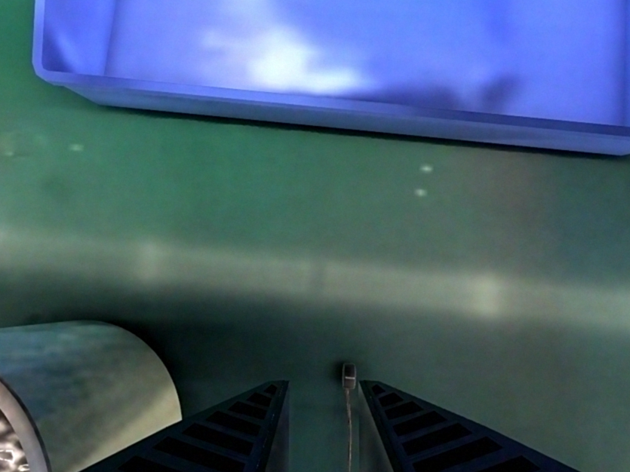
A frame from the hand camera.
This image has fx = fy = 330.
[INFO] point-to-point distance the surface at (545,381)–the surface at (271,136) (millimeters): 157
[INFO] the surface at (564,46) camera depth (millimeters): 148
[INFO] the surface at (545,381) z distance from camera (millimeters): 137
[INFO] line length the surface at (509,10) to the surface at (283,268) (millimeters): 156
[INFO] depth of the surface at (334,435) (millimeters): 136
